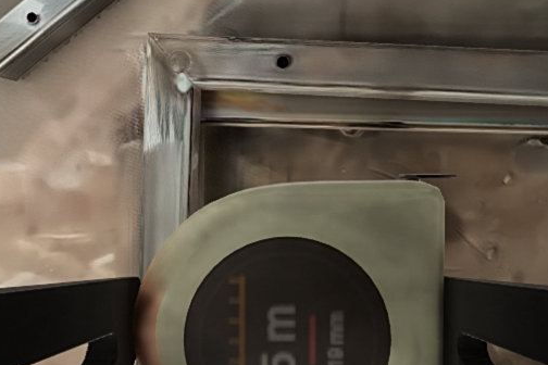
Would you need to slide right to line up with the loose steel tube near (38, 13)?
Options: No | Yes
No
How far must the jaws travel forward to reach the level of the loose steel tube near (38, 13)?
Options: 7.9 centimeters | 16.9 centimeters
7.9 centimeters
